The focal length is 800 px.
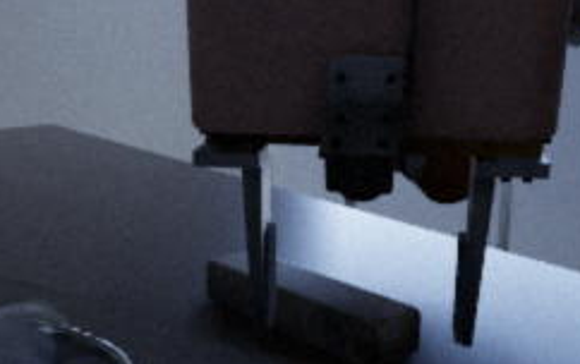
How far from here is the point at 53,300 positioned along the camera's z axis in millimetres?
486

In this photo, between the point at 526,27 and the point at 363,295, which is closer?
the point at 526,27

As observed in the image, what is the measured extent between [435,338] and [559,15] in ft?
0.662

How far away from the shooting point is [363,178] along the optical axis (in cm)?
27.8

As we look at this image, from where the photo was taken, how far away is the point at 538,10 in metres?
0.286

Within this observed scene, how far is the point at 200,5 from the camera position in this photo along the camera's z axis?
0.306m

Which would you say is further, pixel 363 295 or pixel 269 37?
pixel 363 295

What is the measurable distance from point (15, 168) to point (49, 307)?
18.46 inches

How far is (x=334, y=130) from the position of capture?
0.933 ft

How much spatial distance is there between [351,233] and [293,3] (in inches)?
14.04

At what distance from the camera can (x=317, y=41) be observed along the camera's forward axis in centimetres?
29.9

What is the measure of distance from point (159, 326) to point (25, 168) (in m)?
0.512

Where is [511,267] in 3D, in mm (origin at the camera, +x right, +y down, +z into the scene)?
(153, 59, 552)

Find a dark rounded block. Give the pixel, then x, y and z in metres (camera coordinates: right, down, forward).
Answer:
[351,319], at (0.030, 0.068, 0.392)

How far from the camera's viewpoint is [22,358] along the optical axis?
399mm

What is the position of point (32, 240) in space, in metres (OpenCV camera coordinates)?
(-0.200, 0.046, 0.613)

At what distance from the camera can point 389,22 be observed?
0.965 ft
